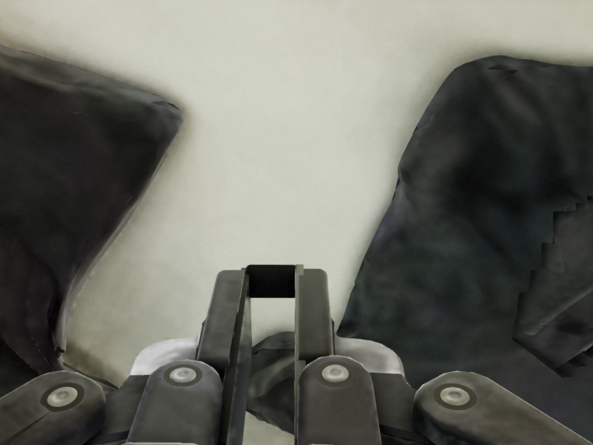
Please report the distance between the lens and the point at (516,273). (Unit: millimetres)
Answer: Somewhere near 311 mm.
Please report the distance between the lens and the point at (336,394). (Unit: millimetres)
Answer: Somewhere near 106 mm.
Please report the distance between the lens and the point at (266,53). (Unit: millimetres)
Answer: Somewhere near 328 mm.
Please report the distance between the lens and the point at (115,143). (Unit: millimetres)
Answer: Somewhere near 315 mm.
Please report the distance between the lens and the point at (62,114). (Unit: millimetres)
Answer: Somewhere near 304 mm.
Please report the distance between the lens and the point at (147,369). (Unit: millimetres)
Answer: Somewhere near 122 mm.
Is the point at (202,85) less than 600 mm away from where the picture was taken? (Y/N)
Answer: Y.
How far from the point at (62,114) is the point at (147,369) (millimetres)?
Answer: My estimate is 212 mm.
